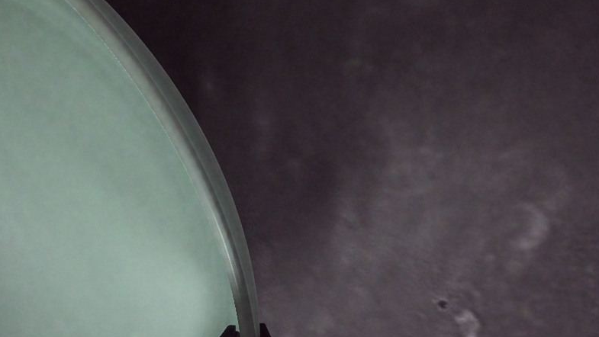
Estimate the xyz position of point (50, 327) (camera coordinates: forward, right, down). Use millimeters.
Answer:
(164, -81, 52)

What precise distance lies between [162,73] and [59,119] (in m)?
0.050

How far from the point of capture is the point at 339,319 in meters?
0.188

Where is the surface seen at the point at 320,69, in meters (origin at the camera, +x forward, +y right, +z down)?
(0.154, 0.006, -0.030)

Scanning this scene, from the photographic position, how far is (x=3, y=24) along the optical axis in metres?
0.126

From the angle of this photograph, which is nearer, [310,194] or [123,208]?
[123,208]

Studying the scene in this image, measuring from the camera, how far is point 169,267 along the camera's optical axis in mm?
135

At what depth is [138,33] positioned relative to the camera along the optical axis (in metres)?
0.171

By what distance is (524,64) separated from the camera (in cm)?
13.5

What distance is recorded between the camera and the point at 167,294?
0.139 metres

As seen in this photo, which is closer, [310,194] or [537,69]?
[537,69]

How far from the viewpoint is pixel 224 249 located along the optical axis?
94 mm

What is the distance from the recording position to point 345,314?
0.186 m

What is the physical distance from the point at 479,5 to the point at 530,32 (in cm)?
1.5

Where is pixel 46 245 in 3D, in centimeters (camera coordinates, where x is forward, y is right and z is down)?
(15.0, -7.6, 2.3)

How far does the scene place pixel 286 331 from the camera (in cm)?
19.9

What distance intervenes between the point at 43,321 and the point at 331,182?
0.105 m

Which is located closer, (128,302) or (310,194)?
(128,302)

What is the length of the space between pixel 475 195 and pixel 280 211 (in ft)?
0.212

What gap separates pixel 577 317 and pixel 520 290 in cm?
1.7

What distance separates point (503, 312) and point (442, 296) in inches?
0.74
